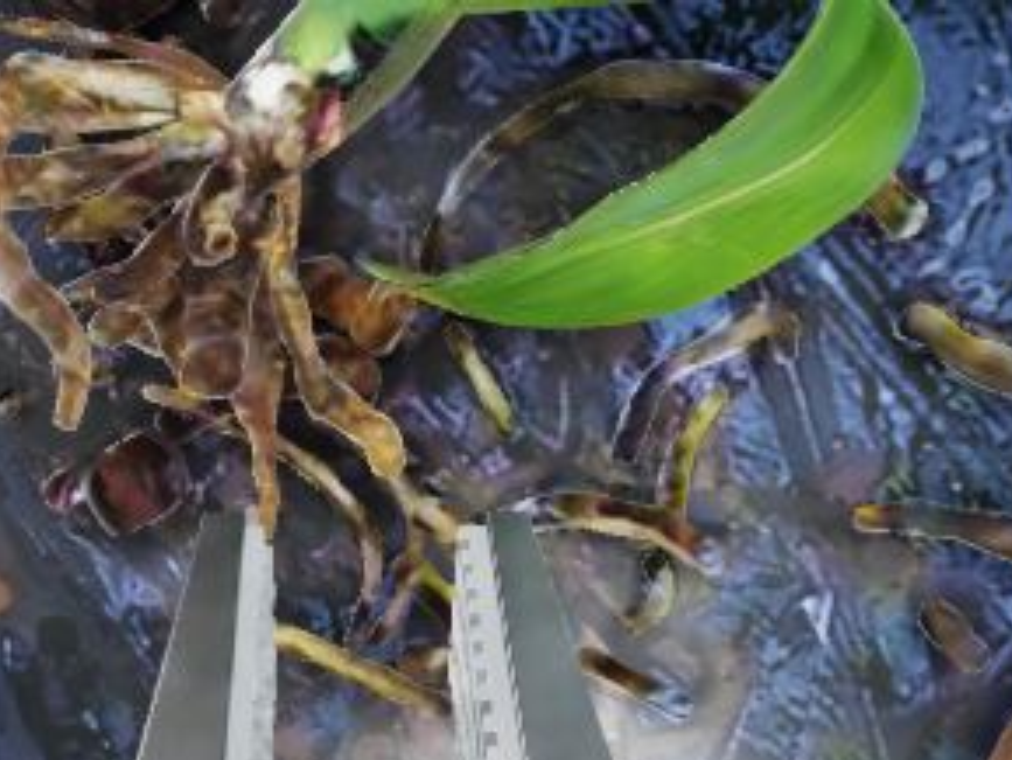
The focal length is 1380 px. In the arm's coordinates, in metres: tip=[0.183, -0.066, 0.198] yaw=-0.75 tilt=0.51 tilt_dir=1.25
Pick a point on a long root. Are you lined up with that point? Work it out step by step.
Long root: pixel (698, 78)
Going straight down, the gripper lands at: (515, 440)
Offset right in the picture: about 0.037 m
Offset up in the picture: about 0.077 m
Picture right, in the arm's axes = (cos(yaw), sin(yaw)) = (cos(-0.75), sin(-0.75)) = (0.732, -0.682)
Picture up, in the arm's axes = (-sin(yaw), cos(yaw)) = (0.682, 0.732)
Move = offset right * picture right + offset up * picture up = 0.037 * (0.732, -0.682) + 0.077 * (0.682, 0.732) = (0.080, 0.031) m
Target = tip + move = (0.183, -0.066) + (0.080, 0.031) = (0.263, -0.035) m
Length of the move = sqrt(0.080^2 + 0.031^2) = 0.086 m
Lined up (within 0.02 m)? 0.086 >= 0.02, so no
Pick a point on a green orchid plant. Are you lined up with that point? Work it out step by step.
Green orchid plant: pixel (225, 323)
Going straight down, the gripper lands at: (515, 440)
Offset right in the picture: about -0.055 m
Offset up in the picture: about 0.028 m
Picture right, in the arm's axes = (cos(yaw), sin(yaw)) = (cos(-0.75), sin(-0.75)) = (0.732, -0.682)
Picture up, in the arm's axes = (-sin(yaw), cos(yaw)) = (0.682, 0.732)
Move = offset right * picture right + offset up * picture up = -0.055 * (0.732, -0.682) + 0.028 * (0.682, 0.732) = (-0.021, 0.058) m
Target = tip + move = (0.183, -0.066) + (-0.021, 0.058) = (0.162, -0.008) m
Length of the move = sqrt((-0.021)^2 + 0.058^2) = 0.062 m
Lined up (within 0.02 m)? 0.062 >= 0.02, so no
